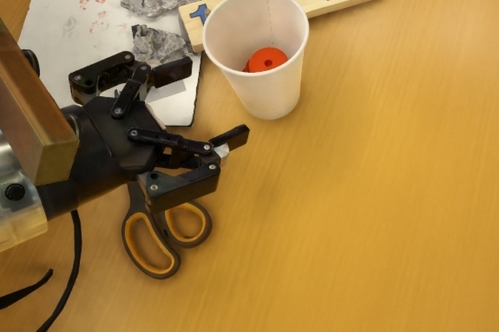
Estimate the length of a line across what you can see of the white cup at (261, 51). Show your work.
Physical span ~ 8.4 cm
Edge pixels: (226, 77), (307, 19)
Span in the image = sqrt((307 - 226)**2 + (77 - 19)**2) = 100 px
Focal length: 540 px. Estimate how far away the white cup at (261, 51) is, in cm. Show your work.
Depth = focal length * physical span / span in the image = 540 * 8.4 / 100 = 45.4 cm
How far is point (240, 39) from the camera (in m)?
0.51
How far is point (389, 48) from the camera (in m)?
0.57
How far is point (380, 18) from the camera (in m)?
0.59
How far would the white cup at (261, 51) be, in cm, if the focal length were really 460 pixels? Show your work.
Depth = focal length * physical span / span in the image = 460 * 8.4 / 100 = 38.6 cm
